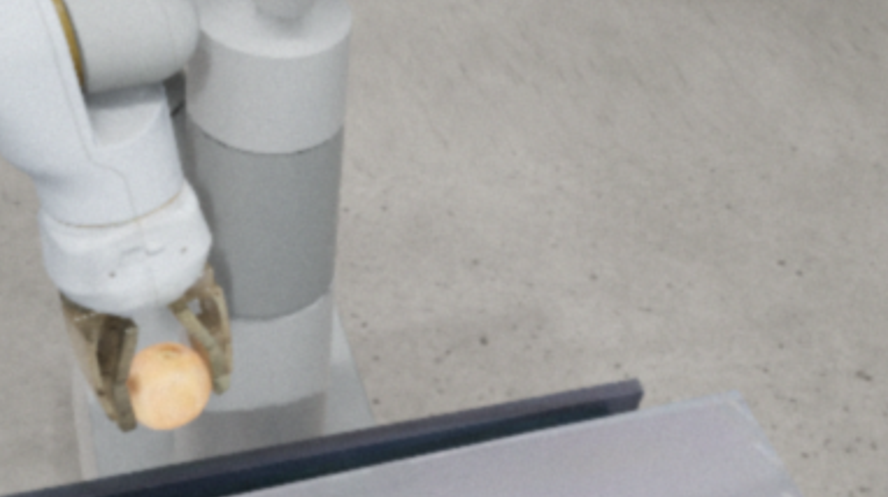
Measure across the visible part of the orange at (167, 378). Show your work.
Physical size ≈ 5.5 cm
Opposite edges: (158, 343), (179, 424)
Size in the image = √((179 - 158)² + (424 - 343)²) = 84 px
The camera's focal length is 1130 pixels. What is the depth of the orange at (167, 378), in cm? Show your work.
Distance from the camera = focal length × physical size / size in the image = 1130 × 5.5 / 84 = 74.0 cm
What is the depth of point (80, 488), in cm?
89.9
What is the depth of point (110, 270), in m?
0.66
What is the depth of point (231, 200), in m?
1.02
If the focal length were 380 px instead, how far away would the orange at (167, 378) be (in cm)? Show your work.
Distance from the camera = focal length × physical size / size in the image = 380 × 5.5 / 84 = 24.9 cm
